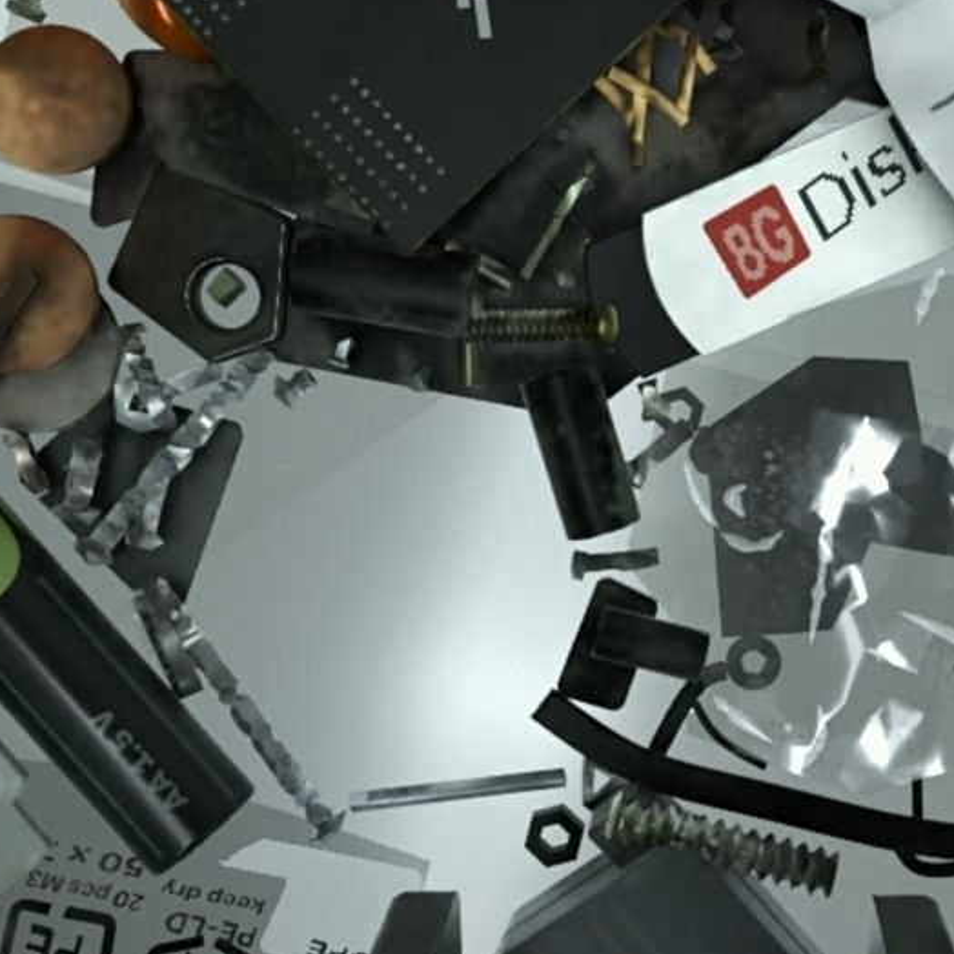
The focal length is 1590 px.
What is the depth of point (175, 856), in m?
0.171
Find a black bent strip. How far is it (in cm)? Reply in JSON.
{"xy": [603, 741], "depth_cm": 17.8}
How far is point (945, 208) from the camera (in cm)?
16.8
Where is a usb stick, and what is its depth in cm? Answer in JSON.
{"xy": [721, 248], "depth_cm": 16.9}
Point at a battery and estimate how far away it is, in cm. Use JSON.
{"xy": [50, 681], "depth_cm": 17.0}
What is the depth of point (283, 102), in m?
0.166
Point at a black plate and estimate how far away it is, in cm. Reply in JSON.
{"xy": [221, 224], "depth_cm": 17.6}
